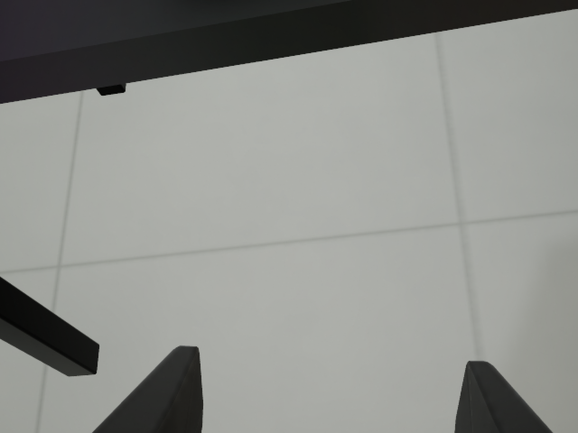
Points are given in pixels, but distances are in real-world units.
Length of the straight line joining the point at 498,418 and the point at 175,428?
3.7 cm
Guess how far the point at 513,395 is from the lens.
9.2 cm
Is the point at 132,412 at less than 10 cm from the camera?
Yes
